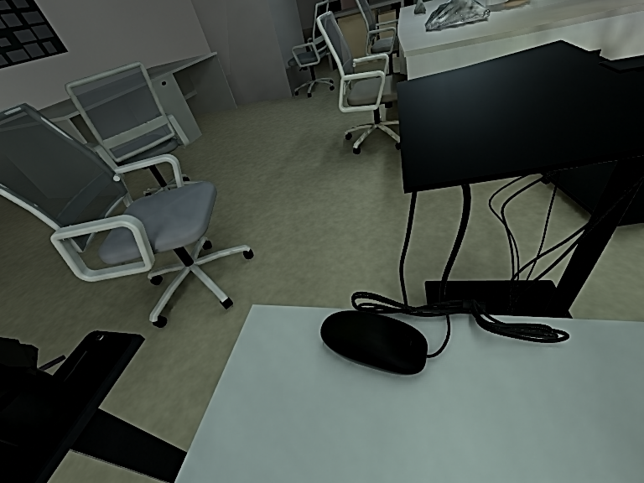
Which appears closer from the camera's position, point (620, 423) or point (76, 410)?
point (620, 423)

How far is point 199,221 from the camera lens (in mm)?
1174

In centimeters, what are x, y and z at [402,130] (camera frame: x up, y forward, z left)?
(14.7, 37.8, -10.7)

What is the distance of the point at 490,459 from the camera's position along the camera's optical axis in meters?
0.23

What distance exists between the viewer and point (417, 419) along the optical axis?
10.37 inches

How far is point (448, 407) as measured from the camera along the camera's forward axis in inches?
10.44

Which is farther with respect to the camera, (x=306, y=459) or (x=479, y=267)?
(x=479, y=267)

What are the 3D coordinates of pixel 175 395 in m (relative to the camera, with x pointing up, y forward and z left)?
(-0.610, 1.132, 0.580)

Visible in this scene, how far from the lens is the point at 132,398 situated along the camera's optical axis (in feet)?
3.80

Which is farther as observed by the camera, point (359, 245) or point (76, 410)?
point (359, 245)

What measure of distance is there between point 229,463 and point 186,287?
148.5 centimetres

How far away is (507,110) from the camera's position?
1.112 ft

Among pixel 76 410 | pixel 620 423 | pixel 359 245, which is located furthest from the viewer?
pixel 359 245

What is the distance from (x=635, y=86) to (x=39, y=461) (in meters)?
0.71

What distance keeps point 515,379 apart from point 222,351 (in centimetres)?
119.5

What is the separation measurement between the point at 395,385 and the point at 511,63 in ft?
1.66

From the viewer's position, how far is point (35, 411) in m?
0.28

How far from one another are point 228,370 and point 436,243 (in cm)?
131.2

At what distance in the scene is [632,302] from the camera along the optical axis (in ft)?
3.39

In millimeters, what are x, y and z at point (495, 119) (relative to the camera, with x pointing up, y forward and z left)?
(142, 332, -202)

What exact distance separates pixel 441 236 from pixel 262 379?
1.35 meters

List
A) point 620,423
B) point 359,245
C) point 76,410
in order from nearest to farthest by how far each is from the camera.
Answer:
point 620,423, point 76,410, point 359,245

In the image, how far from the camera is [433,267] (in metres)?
1.33
